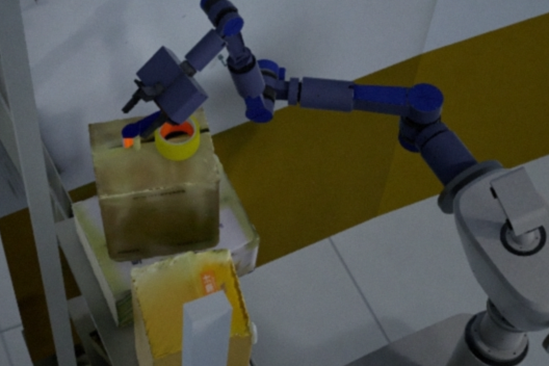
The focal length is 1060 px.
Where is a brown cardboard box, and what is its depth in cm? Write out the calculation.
Location: (136, 188)
Endpoints: (96, 194), (219, 176)
Size in the image = sqrt((219 - 96)^2 + (194 - 176)^2) = 124 px
Physical size: about 26.0 cm
Distance = focal length * physical size / size in the image = 1060 * 26.0 / 124 = 222.3 cm
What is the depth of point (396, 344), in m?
3.20
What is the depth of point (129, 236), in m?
2.35
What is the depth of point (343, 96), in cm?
243.5
